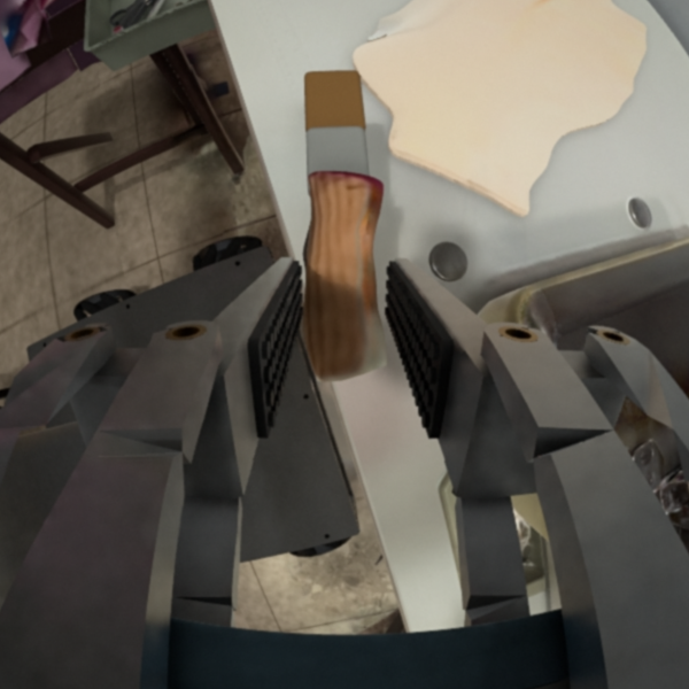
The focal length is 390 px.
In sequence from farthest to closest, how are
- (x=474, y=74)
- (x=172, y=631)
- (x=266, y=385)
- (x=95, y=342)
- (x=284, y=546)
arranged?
(x=284, y=546), (x=474, y=74), (x=266, y=385), (x=95, y=342), (x=172, y=631)

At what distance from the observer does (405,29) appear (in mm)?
233

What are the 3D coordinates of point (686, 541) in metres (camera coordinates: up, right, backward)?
(-0.094, 0.171, -0.121)

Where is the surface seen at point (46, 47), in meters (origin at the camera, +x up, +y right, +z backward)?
(0.494, -0.472, -0.364)

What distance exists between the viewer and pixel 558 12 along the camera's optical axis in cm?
23.7

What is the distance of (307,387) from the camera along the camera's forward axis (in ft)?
2.17

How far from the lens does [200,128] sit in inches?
30.91

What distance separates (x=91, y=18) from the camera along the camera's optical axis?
0.908 feet

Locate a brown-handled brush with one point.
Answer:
(345, 249)

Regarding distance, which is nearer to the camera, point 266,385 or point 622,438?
point 266,385

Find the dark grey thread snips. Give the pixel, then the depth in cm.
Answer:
(124, 23), 31.3 cm

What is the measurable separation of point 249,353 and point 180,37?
474 mm

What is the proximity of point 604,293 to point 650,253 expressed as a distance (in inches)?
1.92

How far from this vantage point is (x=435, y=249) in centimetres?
23.0

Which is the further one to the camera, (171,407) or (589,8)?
(589,8)

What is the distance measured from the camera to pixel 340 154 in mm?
139

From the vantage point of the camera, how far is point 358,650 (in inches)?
0.69

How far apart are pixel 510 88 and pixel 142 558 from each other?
0.33 m

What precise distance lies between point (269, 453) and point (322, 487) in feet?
0.37
